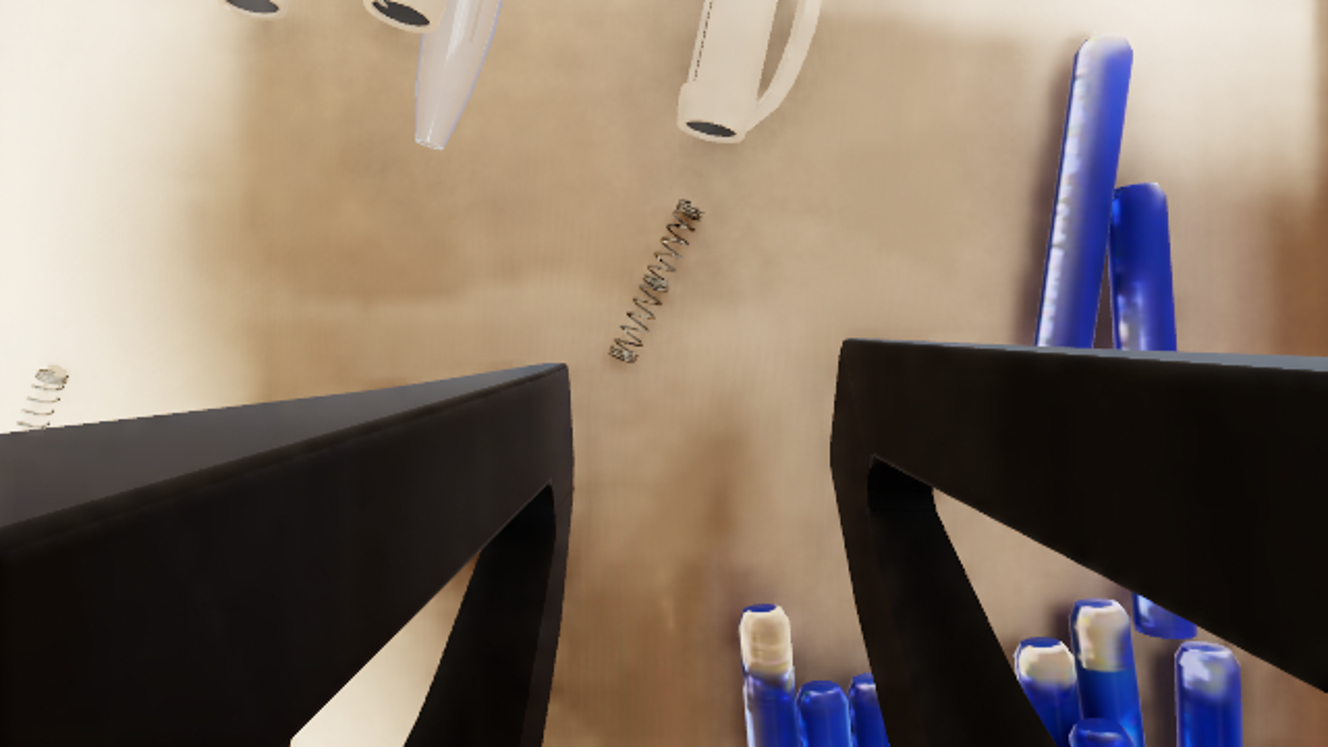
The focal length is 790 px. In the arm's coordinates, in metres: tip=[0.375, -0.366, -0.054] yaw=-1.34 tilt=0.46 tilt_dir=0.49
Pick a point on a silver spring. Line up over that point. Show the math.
Silver spring: pixel (648, 279)
Going straight down, the gripper lands at: (716, 404)
Offset right in the image: about -0.009 m
Offset up in the image: about 0.017 m
Image right, in the arm's axes = (cos(yaw), sin(yaw)) = (cos(-1.34), sin(-1.34)) = (0.229, -0.973)
Image up, in the arm's axes = (-sin(yaw), cos(yaw)) = (0.973, 0.229)
Move = offset right * image right + offset up * image up = -0.009 * (0.229, -0.973) + 0.017 * (0.973, 0.229) = (0.014, 0.013) m
Goal = tip + move = (0.375, -0.366) + (0.014, 0.013) = (0.389, -0.353) m
Distance to move = sqrt(0.014^2 + 0.013^2) = 0.019 m
Lined up already (within 0.02 m)? 0.019 < 0.02, so yes
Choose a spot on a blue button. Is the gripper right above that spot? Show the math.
Blue button: pixel (1067, 277)
Going straight down, the gripper lands at: (716, 404)
Offset right in the image: about 0.044 m
Offset up in the image: about 0.016 m
Image right, in the arm's axes = (cos(yaw), sin(yaw)) = (cos(-1.34), sin(-1.34)) = (0.229, -0.973)
Image up, in the arm's axes = (-sin(yaw), cos(yaw)) = (0.973, 0.229)
Move = offset right * image right + offset up * image up = 0.044 * (0.229, -0.973) + 0.016 * (0.973, 0.229) = (0.026, -0.039) m
Goal = tip + move = (0.375, -0.366) + (0.026, -0.039) = (0.401, -0.405) m
Distance to move = sqrt(0.026^2 + (-0.039)^2) = 0.047 m
Lined up (within 0.02 m)? 0.047 >= 0.02, so no
